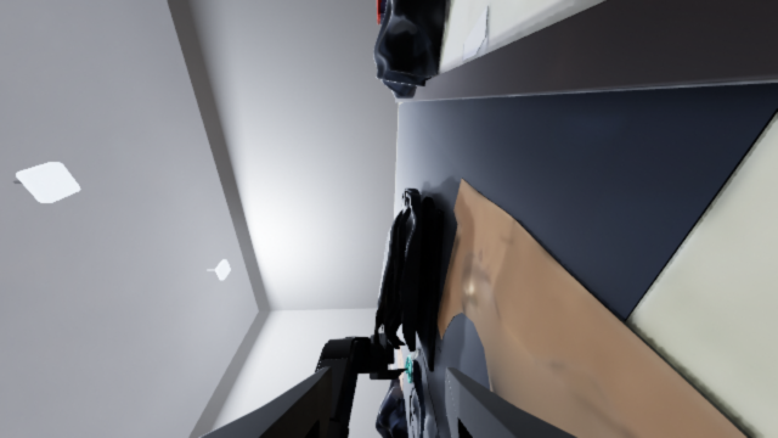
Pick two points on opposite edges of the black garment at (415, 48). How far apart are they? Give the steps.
Actual size ≈ 12.2 cm
Edges: (375, 43), (439, 51)
Size in pixels = sqrt((439 - 375)^2 + (51 - 43)^2) = 64 px
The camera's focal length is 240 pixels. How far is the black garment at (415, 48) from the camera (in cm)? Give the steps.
Depth = focal length * actual size / size in pixels = 240 * 12.2 / 64 = 45.8 cm
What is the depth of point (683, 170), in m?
0.09
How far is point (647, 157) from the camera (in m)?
0.10
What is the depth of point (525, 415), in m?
0.05
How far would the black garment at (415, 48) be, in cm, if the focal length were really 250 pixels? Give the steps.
Depth = focal length * actual size / size in pixels = 250 * 12.2 / 64 = 47.7 cm
